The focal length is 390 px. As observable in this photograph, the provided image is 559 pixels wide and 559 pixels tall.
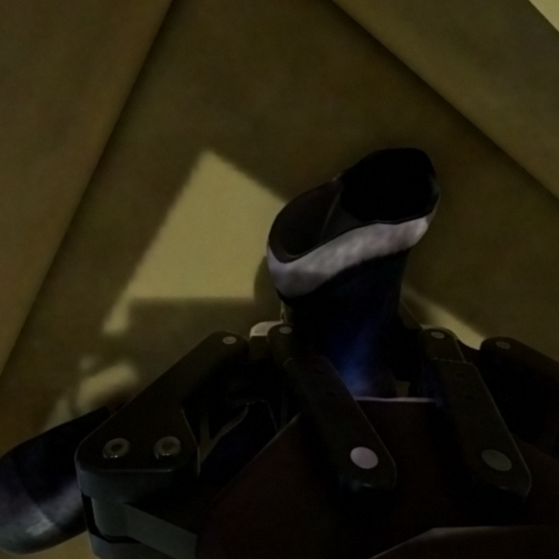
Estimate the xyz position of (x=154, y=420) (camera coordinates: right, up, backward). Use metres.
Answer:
(-0.027, -0.031, -0.085)

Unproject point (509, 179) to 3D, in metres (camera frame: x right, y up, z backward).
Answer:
(0.092, 0.040, -0.157)

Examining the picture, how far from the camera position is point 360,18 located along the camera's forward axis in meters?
0.125

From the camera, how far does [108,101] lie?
0.129m

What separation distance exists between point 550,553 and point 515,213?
15.6cm

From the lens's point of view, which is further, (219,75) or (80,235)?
(80,235)

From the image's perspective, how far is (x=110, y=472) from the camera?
73 millimetres

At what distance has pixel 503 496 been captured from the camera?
0.068m

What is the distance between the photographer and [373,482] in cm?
6.7

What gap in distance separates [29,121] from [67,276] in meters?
0.105

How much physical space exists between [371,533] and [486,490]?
0.022 meters

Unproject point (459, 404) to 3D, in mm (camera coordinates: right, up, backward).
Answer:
(40, -28, -87)

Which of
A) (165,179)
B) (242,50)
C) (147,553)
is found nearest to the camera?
(147,553)

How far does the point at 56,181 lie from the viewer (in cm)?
12.7

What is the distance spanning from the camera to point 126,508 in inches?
2.97

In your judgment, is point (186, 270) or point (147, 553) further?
point (186, 270)

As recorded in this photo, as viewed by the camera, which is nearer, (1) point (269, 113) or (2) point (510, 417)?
(2) point (510, 417)

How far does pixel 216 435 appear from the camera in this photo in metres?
0.113

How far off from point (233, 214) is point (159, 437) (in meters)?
0.104

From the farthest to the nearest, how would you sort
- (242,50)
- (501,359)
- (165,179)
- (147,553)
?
1. (165,179)
2. (242,50)
3. (501,359)
4. (147,553)

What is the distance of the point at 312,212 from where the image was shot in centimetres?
11.8

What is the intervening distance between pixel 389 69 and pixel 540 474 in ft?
0.424

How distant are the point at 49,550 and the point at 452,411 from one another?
10.36 inches
